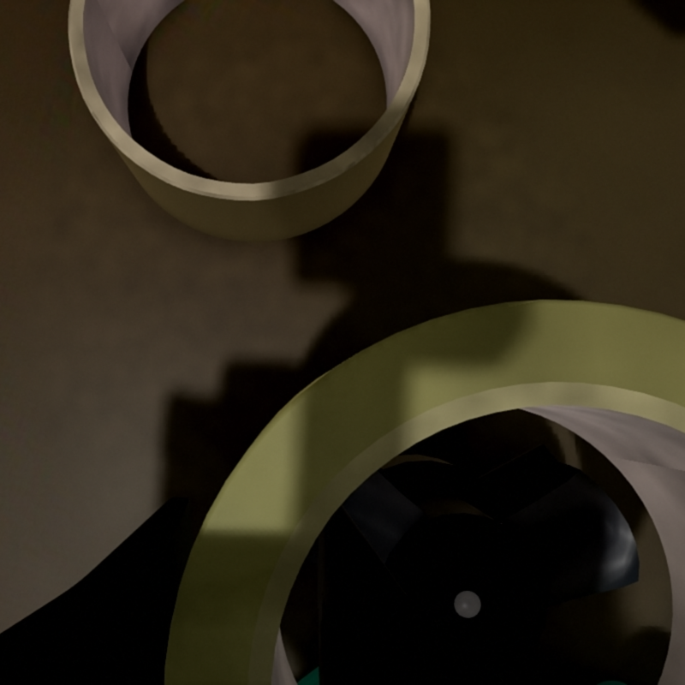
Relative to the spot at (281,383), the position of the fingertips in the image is lower.
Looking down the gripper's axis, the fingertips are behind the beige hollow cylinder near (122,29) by 12.4 centimetres.
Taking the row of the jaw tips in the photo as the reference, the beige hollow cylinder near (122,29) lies above it.
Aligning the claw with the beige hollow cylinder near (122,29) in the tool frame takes 4.3 centimetres to the left and 6.7 centimetres up.
